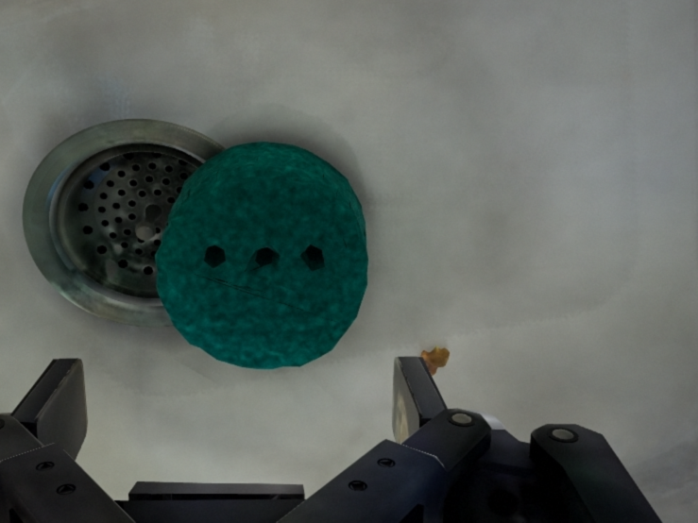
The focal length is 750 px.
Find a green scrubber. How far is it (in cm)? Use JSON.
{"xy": [226, 244], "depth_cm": 30.9}
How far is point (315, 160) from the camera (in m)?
0.324
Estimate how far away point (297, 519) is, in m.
0.112
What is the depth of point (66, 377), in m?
0.181
